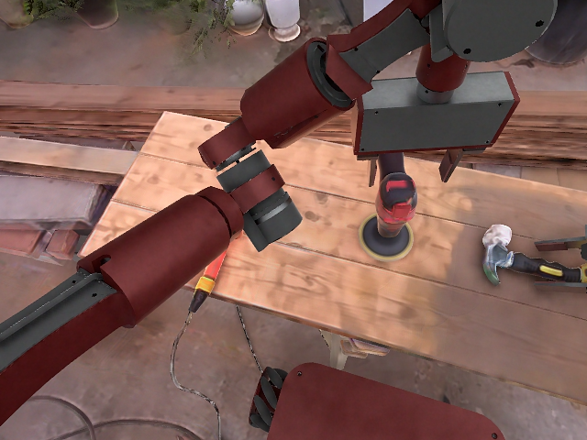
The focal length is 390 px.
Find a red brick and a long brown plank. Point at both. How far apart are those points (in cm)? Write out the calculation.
Red brick: at (36, 242), depth ≈ 111.2 cm
Long brown plank: at (103, 93), depth ≈ 100.1 cm
Gap in the image plane ≈ 46.5 cm
Depth gap = 111.2 − 100.1 = 11.1 cm
Total distance = √(gap in the image plane² + depth gap²) = √(46.5² + 11.1²) = 47.8 cm
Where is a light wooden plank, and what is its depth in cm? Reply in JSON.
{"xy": [70, 159], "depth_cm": 106.0}
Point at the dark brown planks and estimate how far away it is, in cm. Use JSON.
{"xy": [31, 170], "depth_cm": 106.8}
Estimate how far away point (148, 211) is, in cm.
76.7
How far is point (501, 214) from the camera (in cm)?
70.8
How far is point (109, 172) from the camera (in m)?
1.032
